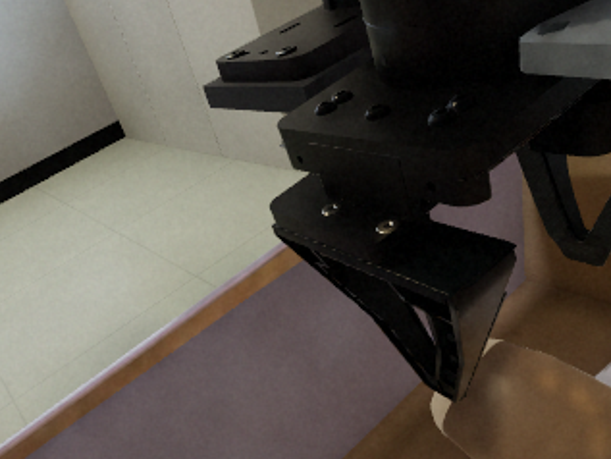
Report the depth value at pixel (97,423). Use millimetres. Just the number.
161
Estimate, in the real 3D scene, the distance from pixel (496,178) to the beige foundation bottle near (513,434). Use millimetres. Just the number.
134
Next, the distance between pixel (249,425) and pixel (450,301). Use millimetres. Just the number.
124
Can you tell me whether pixel (249,425) or pixel (496,178) is closer to the camera?
pixel (249,425)
Distance from pixel (342,436) to pixel (363,87) in millimetres? Just the number.
166
From the camera, how far is the beige foundation bottle near (513,434) in millimetres? Just the number.
204
